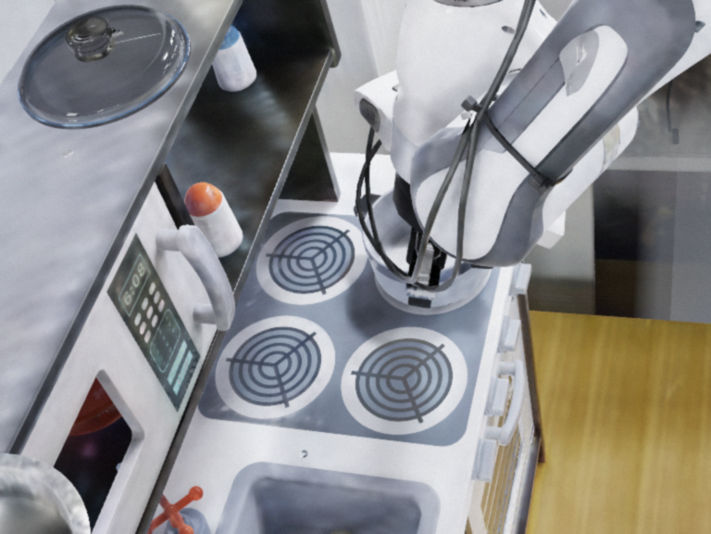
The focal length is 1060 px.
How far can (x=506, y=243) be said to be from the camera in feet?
2.172

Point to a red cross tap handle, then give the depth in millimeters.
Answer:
(184,528), 847 millimeters

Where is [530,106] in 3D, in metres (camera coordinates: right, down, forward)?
(0.098, -0.090, 0.592)

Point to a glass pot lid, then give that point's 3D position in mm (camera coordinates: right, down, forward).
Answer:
(99, 85), at (-168, -119, 698)

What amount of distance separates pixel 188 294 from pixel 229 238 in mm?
93

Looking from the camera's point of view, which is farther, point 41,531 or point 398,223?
point 398,223

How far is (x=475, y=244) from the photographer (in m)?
0.670

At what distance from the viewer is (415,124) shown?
0.779m

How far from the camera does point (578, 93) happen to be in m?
0.570

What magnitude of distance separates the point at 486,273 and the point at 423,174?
357 millimetres

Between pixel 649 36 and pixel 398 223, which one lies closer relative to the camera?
pixel 649 36

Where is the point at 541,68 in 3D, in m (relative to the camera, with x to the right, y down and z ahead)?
(0.101, -0.108, 0.576)

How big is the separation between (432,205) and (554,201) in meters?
0.082

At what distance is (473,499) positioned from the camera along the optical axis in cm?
103.9

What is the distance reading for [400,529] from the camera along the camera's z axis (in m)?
0.933

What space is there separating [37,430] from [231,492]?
0.378 meters

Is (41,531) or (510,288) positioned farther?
(510,288)

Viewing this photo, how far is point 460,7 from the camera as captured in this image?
0.688 metres

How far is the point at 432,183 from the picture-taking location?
0.668 m
